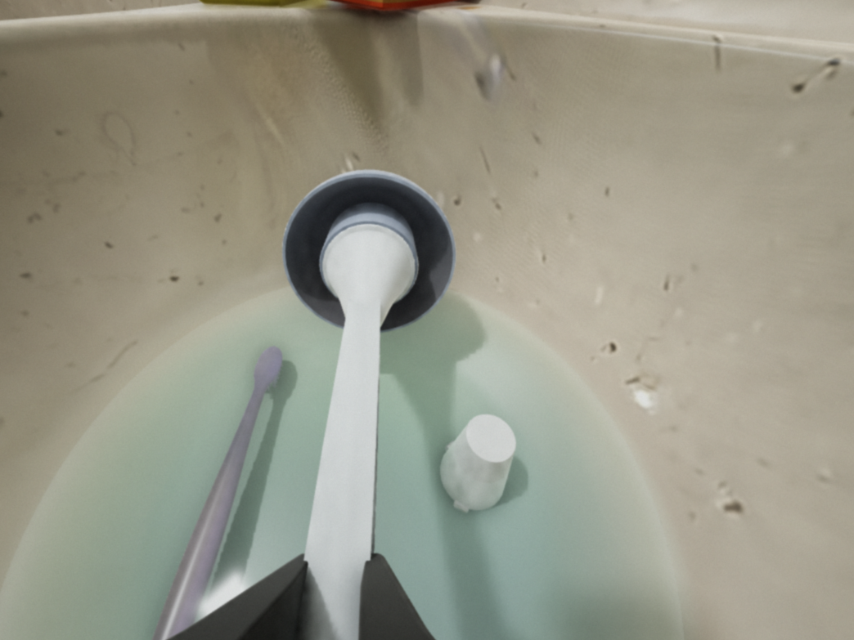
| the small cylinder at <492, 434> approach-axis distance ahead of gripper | 10.3 centimeters |
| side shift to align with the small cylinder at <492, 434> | right: 6.0 centimeters |
